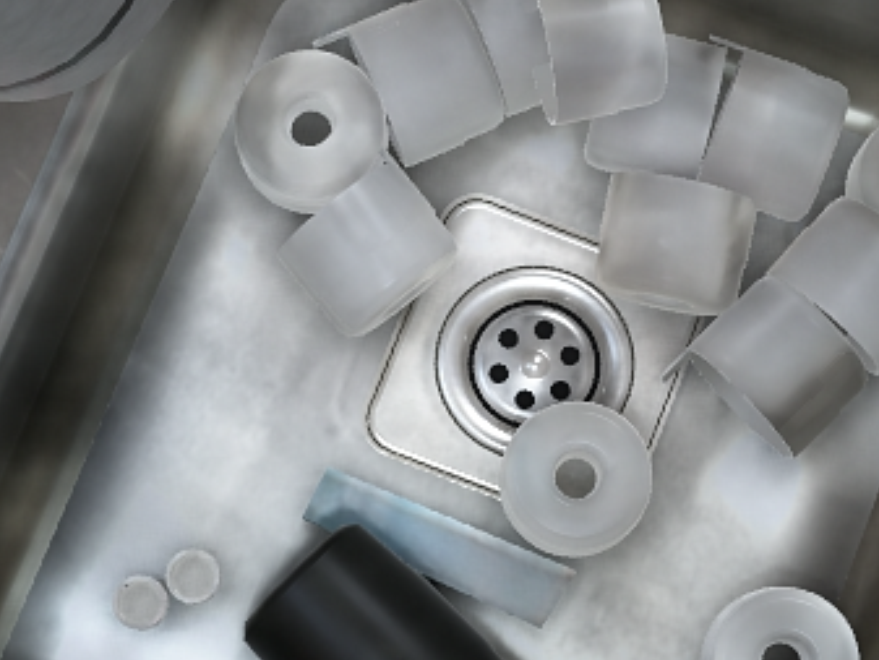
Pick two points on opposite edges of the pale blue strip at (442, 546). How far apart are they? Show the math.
Actual size: about 9.4 cm
Endpoints: (315, 489), (558, 599)
Apparent size = sqrt((558 - 315)^2 + (599 - 489)^2) = 267 px
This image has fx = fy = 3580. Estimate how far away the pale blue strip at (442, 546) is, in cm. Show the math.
Depth = focal length * actual size / apparent size = 3580 * 9.4 / 267 = 126.0 cm
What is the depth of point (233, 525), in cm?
126.3
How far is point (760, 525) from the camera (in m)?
1.271
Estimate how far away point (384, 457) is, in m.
1.268
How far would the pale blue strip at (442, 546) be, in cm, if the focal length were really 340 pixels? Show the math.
Depth = focal length * actual size / apparent size = 340 * 9.4 / 267 = 12.0 cm
